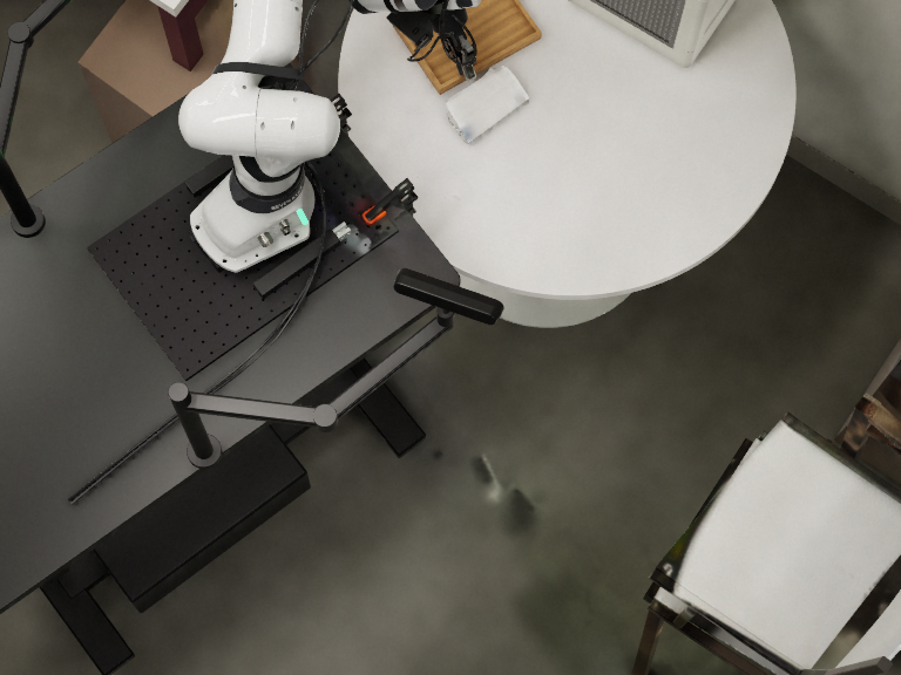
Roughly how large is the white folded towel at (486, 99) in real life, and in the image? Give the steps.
Actual span ≈ 15.8 cm
Endpoints: (451, 126), (516, 78)
Span in the image = √((516 - 451)² + (126 - 78)²) = 81 px
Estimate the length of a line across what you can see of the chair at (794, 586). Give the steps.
Actual span ≈ 42.7 cm
Endpoints: (750, 648), (876, 474)
Span in the image = √((876 - 750)² + (648 - 474)²) = 215 px
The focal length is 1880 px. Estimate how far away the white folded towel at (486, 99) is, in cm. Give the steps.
Depth = focal length × actual span / span in the image = 1880 × 15.8 / 81 = 366.7 cm
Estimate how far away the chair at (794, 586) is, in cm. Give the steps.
Depth = focal length × actual span / span in the image = 1880 × 42.7 / 215 = 373.4 cm
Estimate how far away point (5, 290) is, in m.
3.335
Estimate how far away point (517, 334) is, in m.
4.372
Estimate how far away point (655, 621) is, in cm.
377.0
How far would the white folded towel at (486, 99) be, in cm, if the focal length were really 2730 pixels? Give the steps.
Depth = focal length × actual span / span in the image = 2730 × 15.8 / 81 = 532.5 cm
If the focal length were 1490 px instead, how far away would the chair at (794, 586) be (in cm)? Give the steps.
Depth = focal length × actual span / span in the image = 1490 × 42.7 / 215 = 295.9 cm
